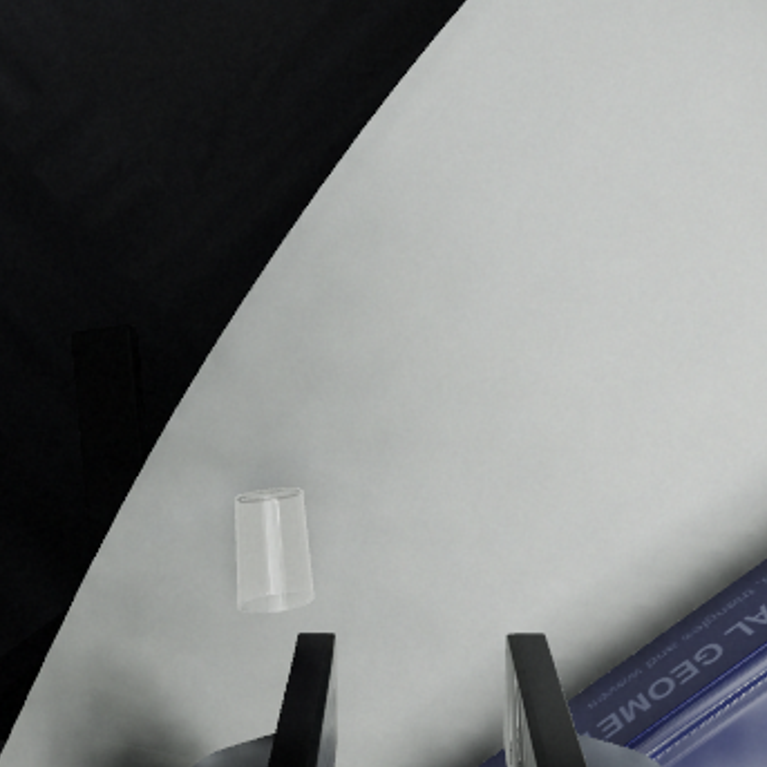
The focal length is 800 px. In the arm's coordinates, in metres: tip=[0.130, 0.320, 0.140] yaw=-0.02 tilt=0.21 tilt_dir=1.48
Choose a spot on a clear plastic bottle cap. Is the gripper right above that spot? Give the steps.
Clear plastic bottle cap: pixel (262, 542)
Going straight down, the gripper lands at: (406, 533)
Offset right in the picture ≈ -0.044 m
Offset up in the picture ≈ 0.002 m
Picture right, in the arm's axes = (cos(yaw), sin(yaw)) = (cos(-0.02), sin(-0.02)) = (1.000, -0.020)
Picture up, in the arm's axes = (-sin(yaw), cos(yaw)) = (0.020, 1.000)
Move = offset right * picture right + offset up * picture up = -0.044 * (1.000, -0.020) + 0.002 * (0.020, 1.000) = (-0.044, 0.003) m
Goal = tip + move = (0.130, 0.320) + (-0.044, 0.003) = (0.086, 0.323) m
Distance to move = sqrt((-0.044)^2 + 0.003^2) = 0.044 m
Lined up (within 0.02 m)? 0.044 >= 0.02, so no
